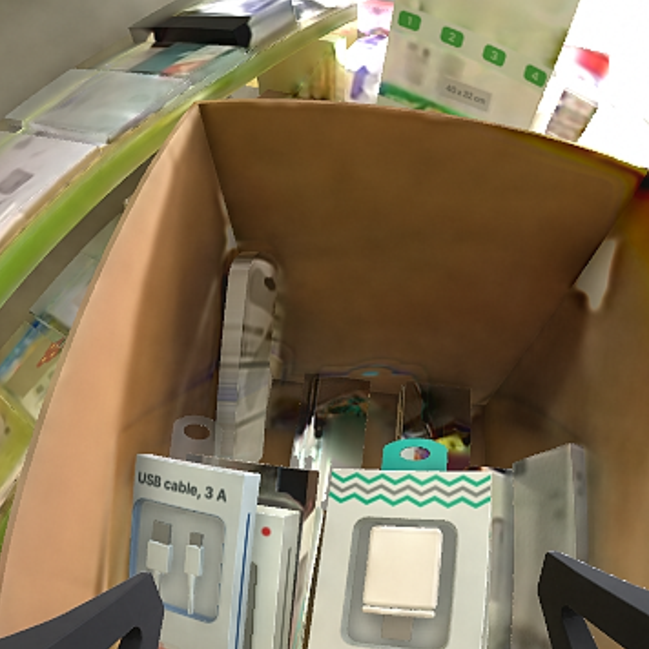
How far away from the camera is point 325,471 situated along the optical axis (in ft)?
1.73

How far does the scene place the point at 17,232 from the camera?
41.0 cm

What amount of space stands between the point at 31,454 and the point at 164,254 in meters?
0.15

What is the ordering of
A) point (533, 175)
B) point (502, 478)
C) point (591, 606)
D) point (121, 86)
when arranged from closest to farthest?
point (591, 606), point (533, 175), point (502, 478), point (121, 86)

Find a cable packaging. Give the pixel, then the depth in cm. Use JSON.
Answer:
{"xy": [186, 525], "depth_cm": 22.4}

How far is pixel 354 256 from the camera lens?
0.40 metres

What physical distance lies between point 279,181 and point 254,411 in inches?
7.34

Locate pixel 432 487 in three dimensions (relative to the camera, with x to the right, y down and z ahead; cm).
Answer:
(5.9, 8.7, 22.6)

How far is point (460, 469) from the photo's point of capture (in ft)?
1.66

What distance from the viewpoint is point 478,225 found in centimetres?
33.7

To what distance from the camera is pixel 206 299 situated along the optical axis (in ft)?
1.16

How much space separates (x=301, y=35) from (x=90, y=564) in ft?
2.66

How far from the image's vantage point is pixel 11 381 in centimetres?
59.9

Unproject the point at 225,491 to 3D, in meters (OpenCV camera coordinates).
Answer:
(-0.053, 0.087, 0.224)

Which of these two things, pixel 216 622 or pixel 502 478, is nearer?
pixel 216 622

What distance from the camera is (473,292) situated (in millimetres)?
406

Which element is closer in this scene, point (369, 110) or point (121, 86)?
point (369, 110)

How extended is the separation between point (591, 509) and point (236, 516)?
10.44 inches
